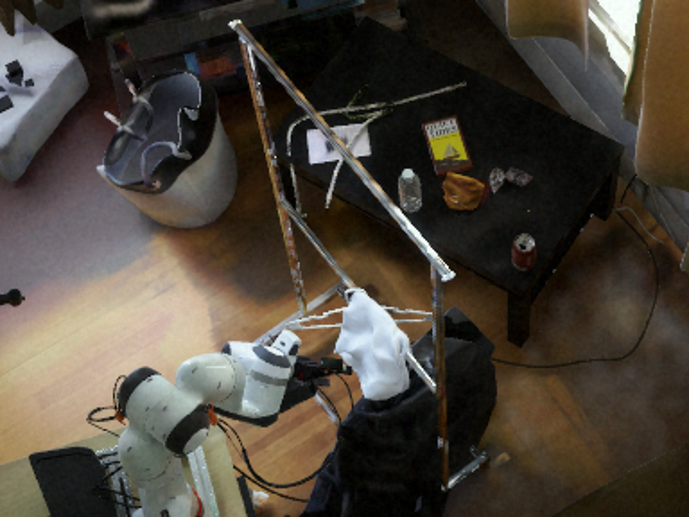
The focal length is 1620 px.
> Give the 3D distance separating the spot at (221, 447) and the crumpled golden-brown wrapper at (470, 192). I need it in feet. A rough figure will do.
3 ft
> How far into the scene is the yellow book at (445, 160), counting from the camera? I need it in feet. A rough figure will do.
16 ft
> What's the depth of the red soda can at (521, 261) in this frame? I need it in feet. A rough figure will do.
15 ft
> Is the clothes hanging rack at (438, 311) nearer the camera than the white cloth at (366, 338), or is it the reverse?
The clothes hanging rack
